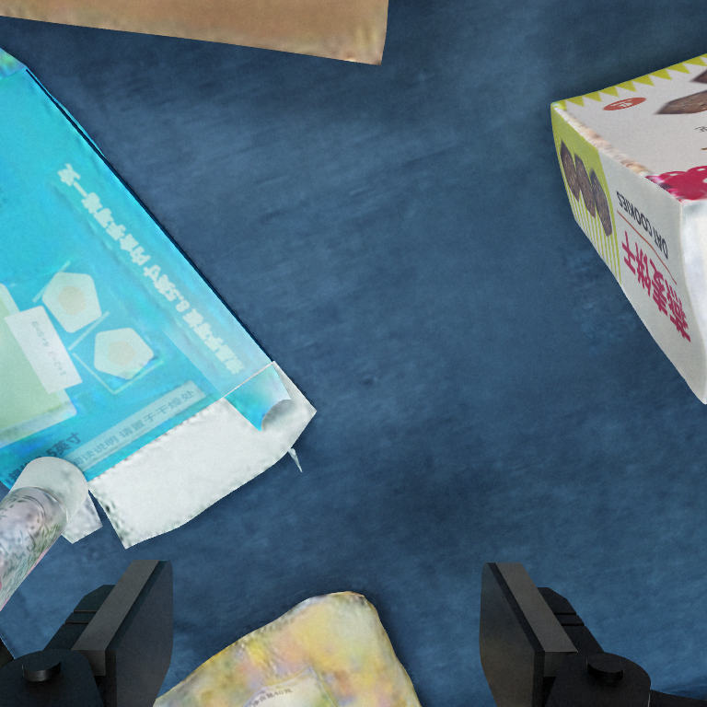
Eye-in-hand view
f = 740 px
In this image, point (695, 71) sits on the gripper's right.
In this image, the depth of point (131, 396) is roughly 351 millimeters.
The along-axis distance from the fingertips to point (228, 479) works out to 208 millimeters.
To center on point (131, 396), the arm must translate left.
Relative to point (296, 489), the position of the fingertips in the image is lower.
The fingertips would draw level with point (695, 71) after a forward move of 126 millimeters.
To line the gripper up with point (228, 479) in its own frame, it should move 49 millimeters left and 35 millimeters down.
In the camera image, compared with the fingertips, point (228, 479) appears higher.
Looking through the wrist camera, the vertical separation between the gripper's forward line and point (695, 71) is 134 millimeters up.
